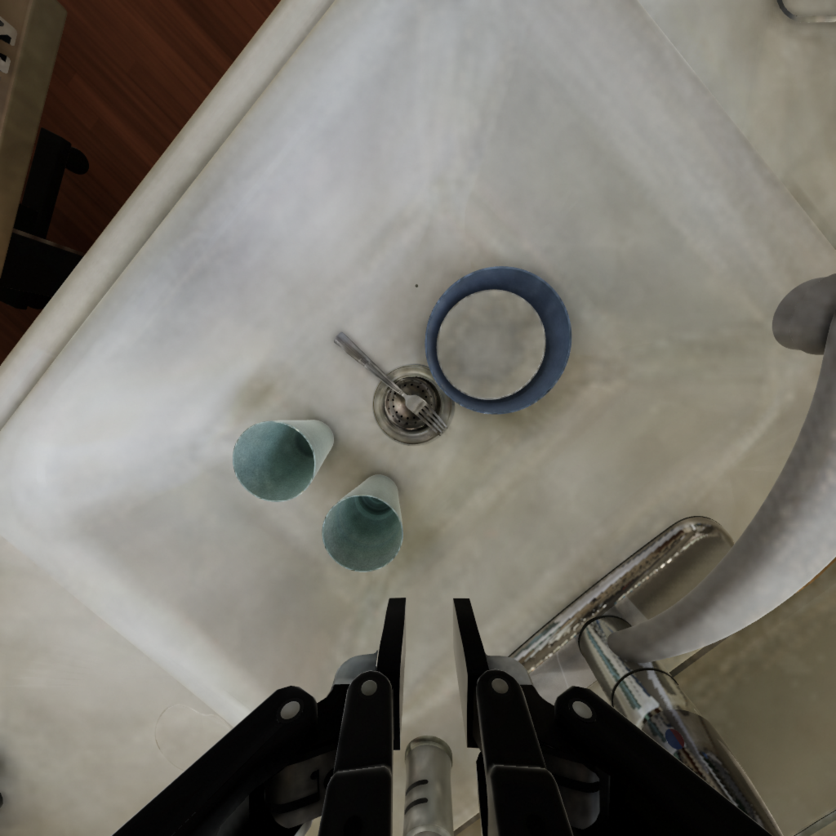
[request] Along the direction of approach, how far does the small bowl located at 478,355 lie ahead of the tips in centimeters? No need to be exact. Digits only.
[reply] 29
[request] Whether the teal cup located at 264,449 is to the gripper's right.
[reply] no
[request] how far in front of the tool tip is the grey air gap cap located at 429,766, along the approach
I need it in centimeters. No need to be exact. Digits only.
[reply] 14
[request] Should the gripper go up or down in the onboard camera view so it's aimed squarely at the teal cup located at 264,449?
[reply] up
